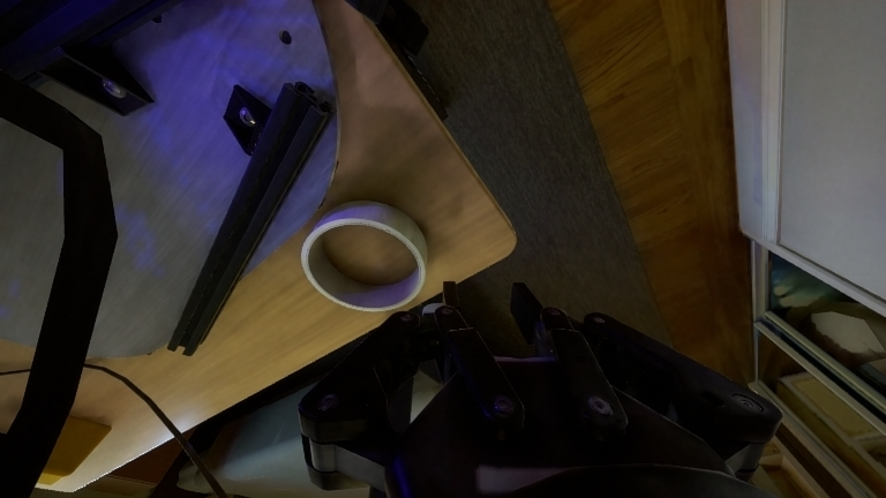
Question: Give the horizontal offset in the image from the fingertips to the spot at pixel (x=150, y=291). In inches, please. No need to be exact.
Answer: Left by 11 in

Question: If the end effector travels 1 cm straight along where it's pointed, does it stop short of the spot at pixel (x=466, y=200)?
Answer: Yes

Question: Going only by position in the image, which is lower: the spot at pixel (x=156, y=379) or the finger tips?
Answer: The spot at pixel (x=156, y=379)

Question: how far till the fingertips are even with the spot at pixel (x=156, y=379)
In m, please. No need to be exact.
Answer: 0.11 m

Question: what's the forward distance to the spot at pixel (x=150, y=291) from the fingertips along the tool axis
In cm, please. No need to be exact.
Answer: 5 cm

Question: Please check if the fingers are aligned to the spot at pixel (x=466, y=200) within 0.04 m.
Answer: No

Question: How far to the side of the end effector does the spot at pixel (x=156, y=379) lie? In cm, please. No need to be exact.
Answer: Left by 38 cm

